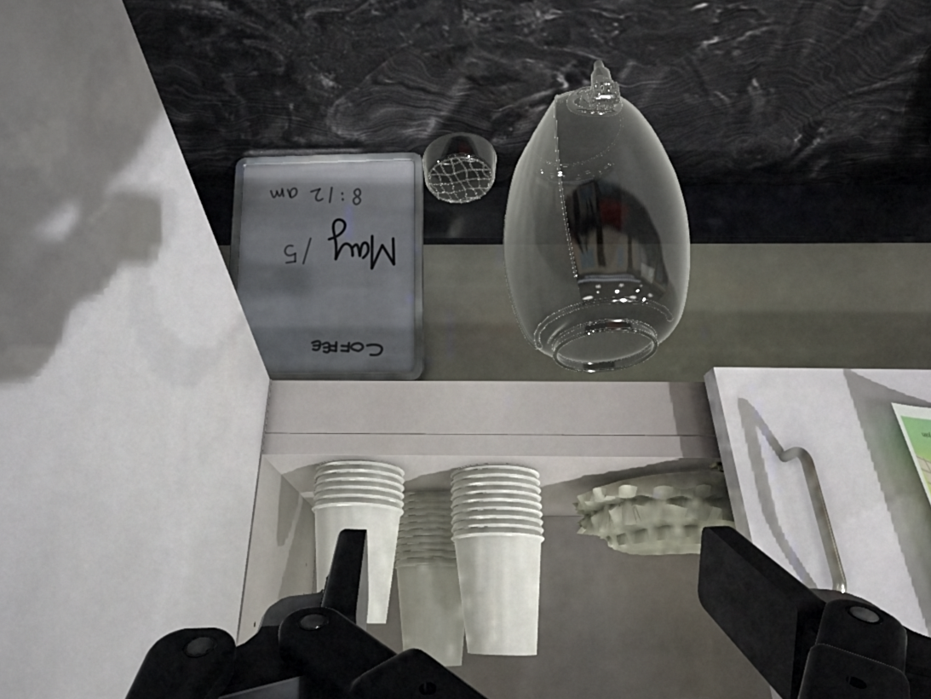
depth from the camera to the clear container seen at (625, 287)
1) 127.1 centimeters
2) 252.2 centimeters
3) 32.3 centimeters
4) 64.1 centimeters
4
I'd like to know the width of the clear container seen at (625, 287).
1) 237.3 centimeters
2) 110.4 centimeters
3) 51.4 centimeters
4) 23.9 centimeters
4
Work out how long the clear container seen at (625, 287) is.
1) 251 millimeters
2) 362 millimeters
2
